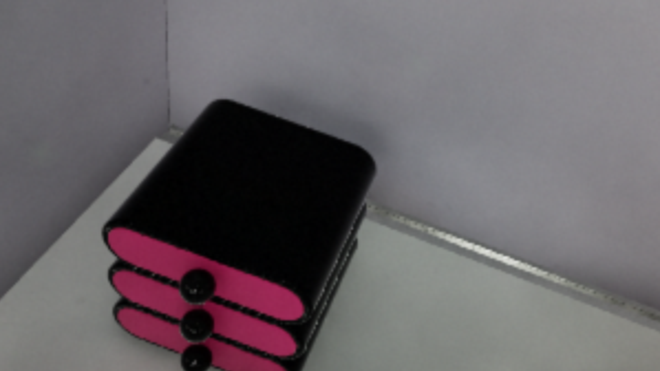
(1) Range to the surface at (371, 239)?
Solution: 86.5 cm.
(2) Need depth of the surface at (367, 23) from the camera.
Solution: 74.9 cm.
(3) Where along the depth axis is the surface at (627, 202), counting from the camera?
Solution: 77.1 cm.
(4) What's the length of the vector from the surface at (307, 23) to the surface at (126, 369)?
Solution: 41.7 cm.
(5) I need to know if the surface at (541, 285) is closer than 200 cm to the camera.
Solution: Yes.
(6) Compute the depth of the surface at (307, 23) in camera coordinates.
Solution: 78.0 cm.
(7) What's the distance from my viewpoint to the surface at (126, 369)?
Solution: 70.9 cm.
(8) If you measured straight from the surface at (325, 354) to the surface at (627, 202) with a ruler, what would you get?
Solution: 39.5 cm.
